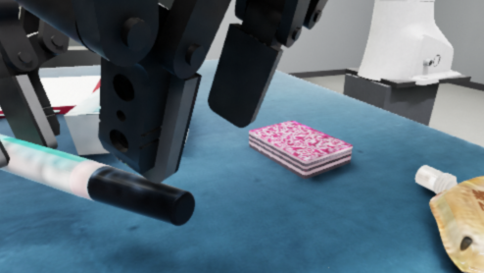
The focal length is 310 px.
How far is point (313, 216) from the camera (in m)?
0.216
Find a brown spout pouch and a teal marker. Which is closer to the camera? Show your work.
Brown spout pouch: at (478, 226), depth ≈ 17.8 cm
Teal marker: at (50, 173), depth ≈ 13.4 cm
Comparison: 13.4 < 17.8
Closer to the camera: teal marker
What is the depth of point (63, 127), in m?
0.360
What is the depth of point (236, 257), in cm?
17.9
